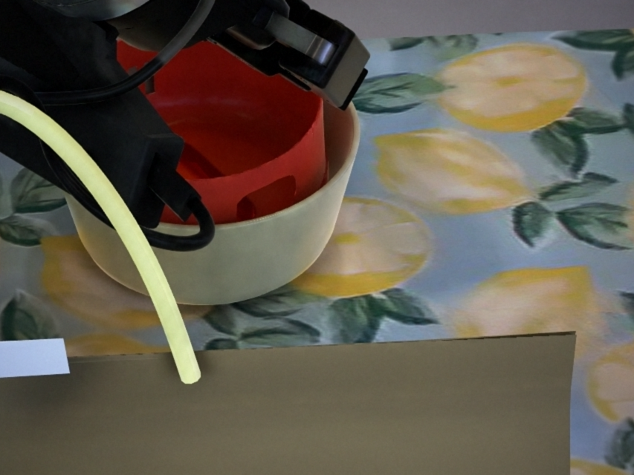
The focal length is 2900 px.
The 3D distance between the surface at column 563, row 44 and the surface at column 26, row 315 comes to 0.34 metres.
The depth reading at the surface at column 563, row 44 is 1.52 metres.
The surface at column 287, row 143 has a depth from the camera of 1.40 metres.
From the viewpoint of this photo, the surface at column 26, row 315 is 1.36 metres away.
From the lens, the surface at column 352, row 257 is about 1.39 metres away.
